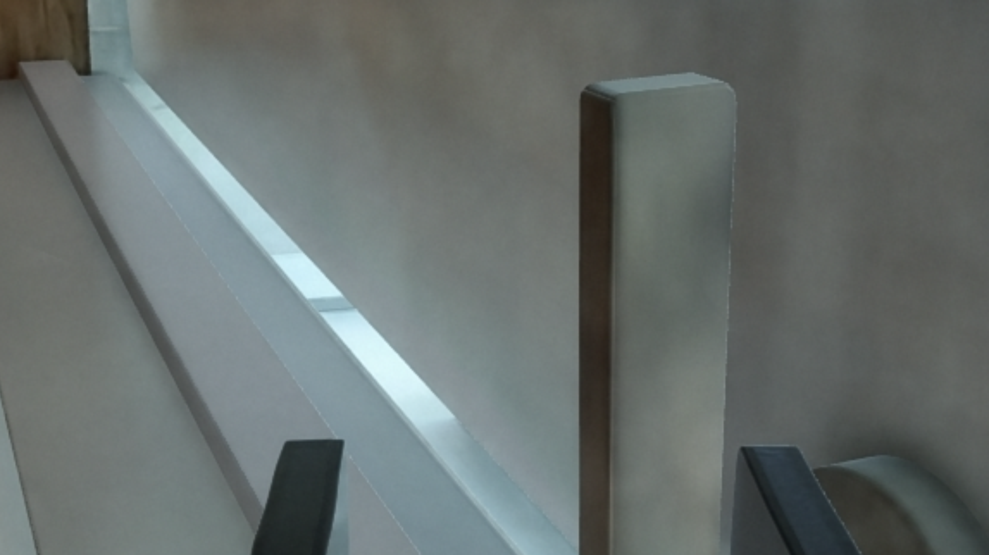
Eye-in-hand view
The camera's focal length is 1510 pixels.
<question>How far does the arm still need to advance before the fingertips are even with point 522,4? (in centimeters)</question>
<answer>Around 26 cm</answer>
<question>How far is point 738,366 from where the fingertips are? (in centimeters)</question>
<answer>Around 16 cm</answer>
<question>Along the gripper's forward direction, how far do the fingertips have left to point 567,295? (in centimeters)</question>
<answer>Around 23 cm</answer>
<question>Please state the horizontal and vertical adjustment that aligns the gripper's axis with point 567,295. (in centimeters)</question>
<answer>Right by 2 cm / down by 4 cm</answer>
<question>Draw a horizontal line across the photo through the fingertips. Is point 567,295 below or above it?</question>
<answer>Above</answer>
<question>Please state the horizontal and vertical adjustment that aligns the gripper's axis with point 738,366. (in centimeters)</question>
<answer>Right by 5 cm / down by 3 cm</answer>
